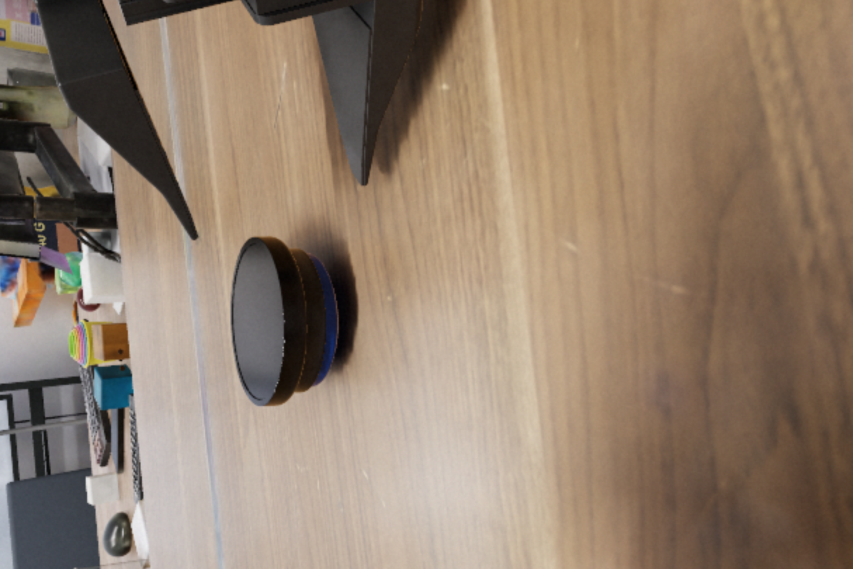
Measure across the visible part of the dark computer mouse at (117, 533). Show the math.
Real size ~ 7.9 cm
Edge pixels: (117, 512), (117, 557)
Apparent size = 557 - 512 = 45 px
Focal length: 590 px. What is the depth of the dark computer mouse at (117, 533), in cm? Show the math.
Distance = focal length * real size / apparent size = 590 * 7.9 / 45 = 103.6 cm
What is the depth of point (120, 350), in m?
0.902
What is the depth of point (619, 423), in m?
0.182
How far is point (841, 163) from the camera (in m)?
0.132
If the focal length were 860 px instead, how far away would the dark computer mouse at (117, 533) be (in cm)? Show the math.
Distance = focal length * real size / apparent size = 860 * 7.9 / 45 = 151.0 cm
